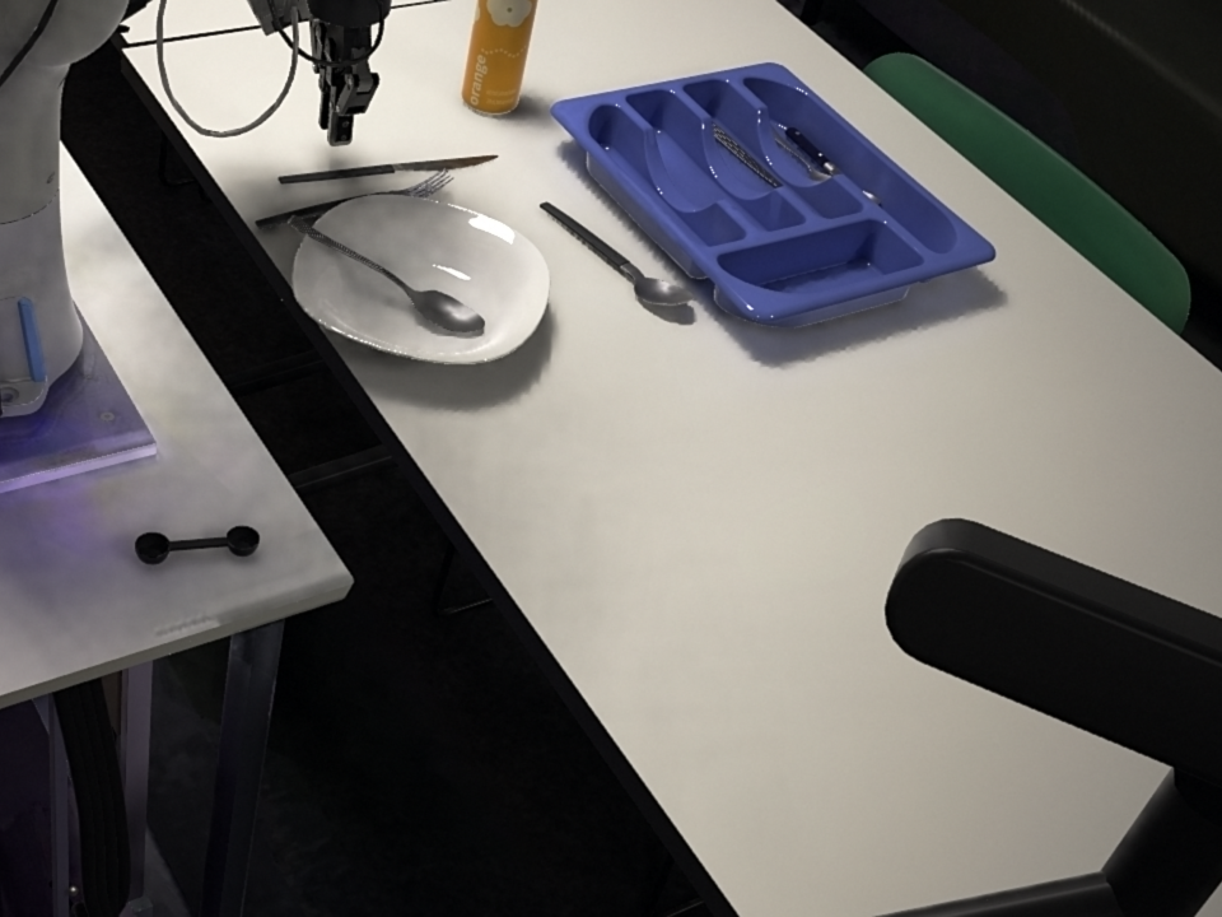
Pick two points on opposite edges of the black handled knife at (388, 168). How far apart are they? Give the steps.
True size ≈ 20.7 cm
Edge pixels: (278, 179), (488, 160)
Size in the image = √((488 − 278)² + (179 − 160)²) = 211 px
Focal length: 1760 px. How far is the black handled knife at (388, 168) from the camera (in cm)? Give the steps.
Distance = focal length × true size ÷ size in the image = 1760 × 20.7 ÷ 211 = 172.7 cm
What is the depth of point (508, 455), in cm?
137.3
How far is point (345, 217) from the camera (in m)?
1.51
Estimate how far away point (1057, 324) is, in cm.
159.5
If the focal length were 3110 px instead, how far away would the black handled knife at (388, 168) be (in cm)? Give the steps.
Distance = focal length × true size ÷ size in the image = 3110 × 20.7 ÷ 211 = 305.1 cm
